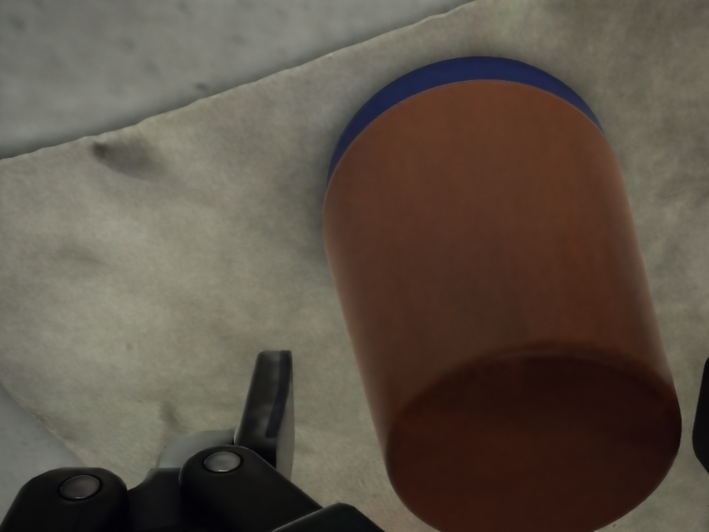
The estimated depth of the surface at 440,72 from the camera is 20 centimeters.
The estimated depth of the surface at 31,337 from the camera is 25 centimeters.
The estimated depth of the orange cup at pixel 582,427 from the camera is 14 centimeters.
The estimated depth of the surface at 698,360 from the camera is 27 centimeters.
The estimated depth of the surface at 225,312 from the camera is 25 centimeters.
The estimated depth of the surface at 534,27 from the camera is 20 centimeters.
